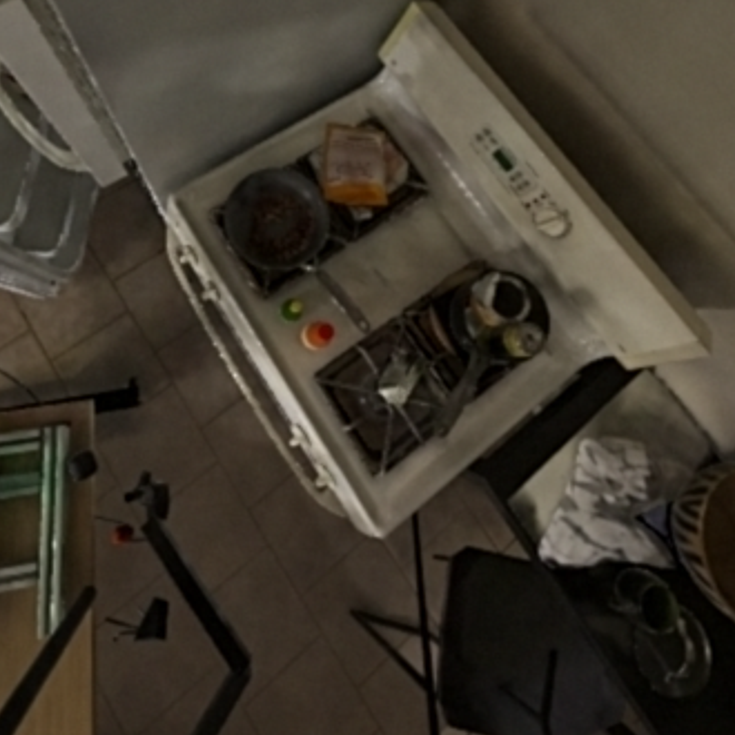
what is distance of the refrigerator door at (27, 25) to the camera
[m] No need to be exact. 0.4
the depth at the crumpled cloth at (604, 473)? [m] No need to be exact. 1.3
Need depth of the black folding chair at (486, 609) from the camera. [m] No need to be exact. 1.7
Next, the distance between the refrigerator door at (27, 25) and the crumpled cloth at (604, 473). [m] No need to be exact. 1.4
